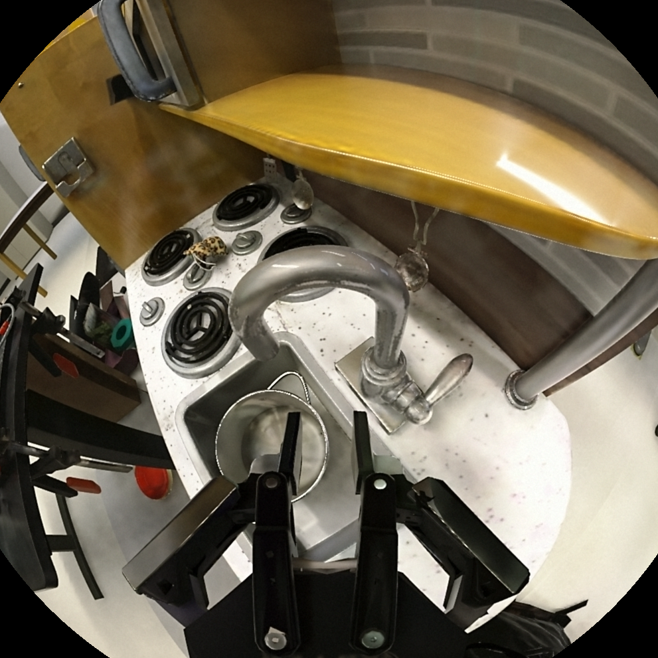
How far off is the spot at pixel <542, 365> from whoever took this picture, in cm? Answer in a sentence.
The spot at pixel <542, 365> sits about 19.0 cm away.
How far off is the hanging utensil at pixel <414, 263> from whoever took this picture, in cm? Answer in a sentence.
The hanging utensil at pixel <414, 263> sits about 24.3 cm away.
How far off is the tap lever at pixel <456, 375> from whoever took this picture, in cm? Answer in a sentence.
The tap lever at pixel <456, 375> sits about 20.9 cm away.
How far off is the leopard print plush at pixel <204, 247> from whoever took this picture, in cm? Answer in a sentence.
The leopard print plush at pixel <204, 247> sits about 36.1 cm away.
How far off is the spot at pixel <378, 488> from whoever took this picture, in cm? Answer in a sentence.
The spot at pixel <378, 488> sits about 8.7 cm away.
